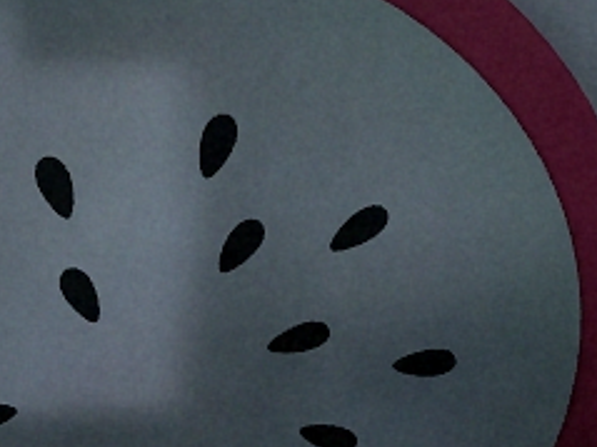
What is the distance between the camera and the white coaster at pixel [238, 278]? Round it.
8 cm, roughly.

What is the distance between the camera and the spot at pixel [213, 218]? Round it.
8 cm, roughly.

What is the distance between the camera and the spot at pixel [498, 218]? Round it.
8 cm, roughly.

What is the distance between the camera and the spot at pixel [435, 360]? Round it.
9 cm, roughly.

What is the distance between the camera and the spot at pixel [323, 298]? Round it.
8 cm, roughly.

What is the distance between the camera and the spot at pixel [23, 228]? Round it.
8 cm, roughly.

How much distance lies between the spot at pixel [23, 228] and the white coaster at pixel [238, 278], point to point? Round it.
Around 2 cm.

